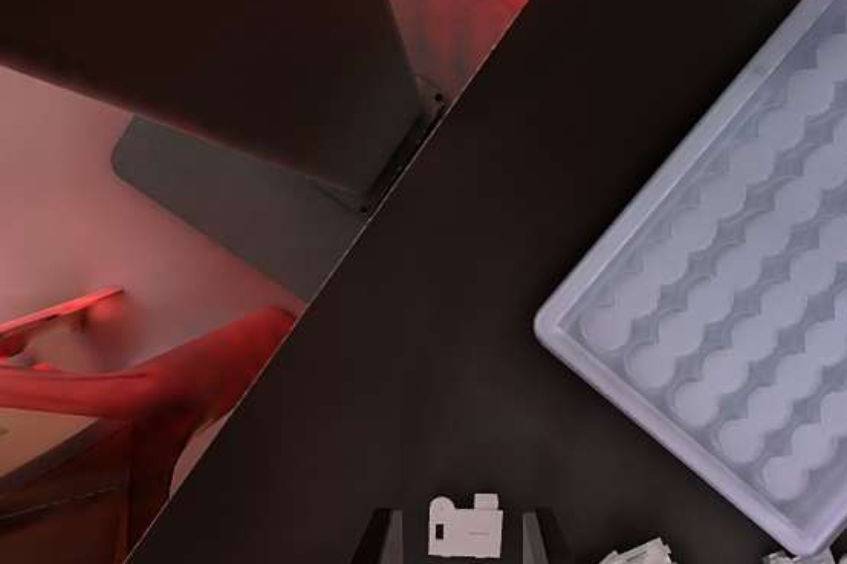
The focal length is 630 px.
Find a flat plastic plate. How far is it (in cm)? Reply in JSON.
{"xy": [468, 525], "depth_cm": 17.3}
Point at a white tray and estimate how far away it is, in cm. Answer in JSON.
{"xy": [818, 263], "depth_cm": 16.4}
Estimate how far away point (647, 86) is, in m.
0.17
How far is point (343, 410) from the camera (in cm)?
17.5
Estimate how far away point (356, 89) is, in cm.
52.5
